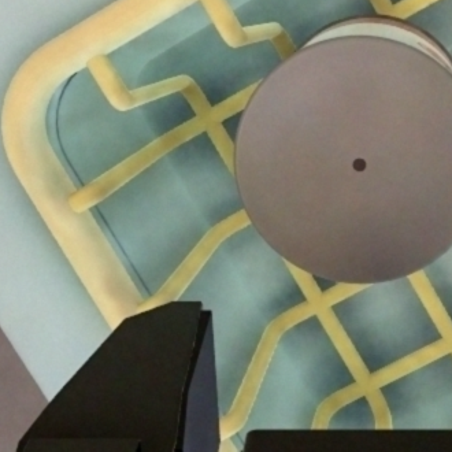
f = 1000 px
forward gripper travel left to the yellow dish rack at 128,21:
4.6 cm
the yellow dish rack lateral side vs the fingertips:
left
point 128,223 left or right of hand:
left
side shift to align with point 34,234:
left: 6.9 cm
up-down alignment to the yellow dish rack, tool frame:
up: 4.6 cm
